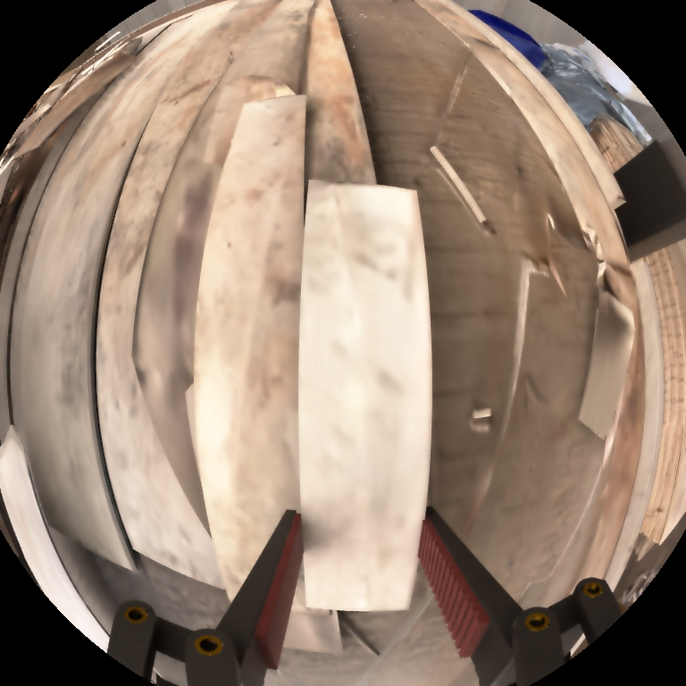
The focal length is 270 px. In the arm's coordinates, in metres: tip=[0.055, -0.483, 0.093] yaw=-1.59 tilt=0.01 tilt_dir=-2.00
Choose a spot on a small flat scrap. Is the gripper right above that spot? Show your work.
Small flat scrap: pixel (607, 388)
Spot straight below the gripper: (356, 503)
Offset right in the image ≈ 0.187 m
Offset up in the image ≈ 0.055 m
Image right, in the arm's axes = (cos(yaw), sin(yaw)) = (cos(-1.59), sin(-1.59)) = (-0.019, -1.000)
Image up, in the arm's axes = (-sin(yaw), cos(yaw)) = (1.000, -0.019)
Move = offset right × image right + offset up × image up = 0.187 × (-0.019, -1.000) + 0.055 × (1.000, -0.019) = (0.051, -0.188) m
New position = tip + move = (0.055, -0.483) + (0.051, -0.188) = (0.106, -0.671) m
Length of the move = √(0.051² + (-0.188)²) = 0.195 m
Lined up (within 0.02 m)? 0.195 ≥ 0.02, so no
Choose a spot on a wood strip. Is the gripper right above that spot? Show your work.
Wood strip: pixel (241, 96)
Spot straight below the gripper: (356, 503)
Offset right in the image ≈ -0.091 m
Offset up in the image ≈ 0.295 m
Image right, in the arm's axes = (cos(yaw), sin(yaw)) = (cos(-1.59), sin(-1.59)) = (-0.019, -1.000)
Image up, in the arm's axes = (-sin(yaw), cos(yaw)) = (1.000, -0.019)
Move = offset right × image right + offset up × image up = -0.091 × (-0.019, -1.000) + 0.295 × (1.000, -0.019) = (0.297, 0.085) m
New position = tip + move = (0.055, -0.483) + (0.297, 0.085) = (0.352, -0.398) m
Length of the move = √(0.297² + 0.085²) = 0.309 m
Lined up (within 0.02 m)? 0.309 ≥ 0.02, so no
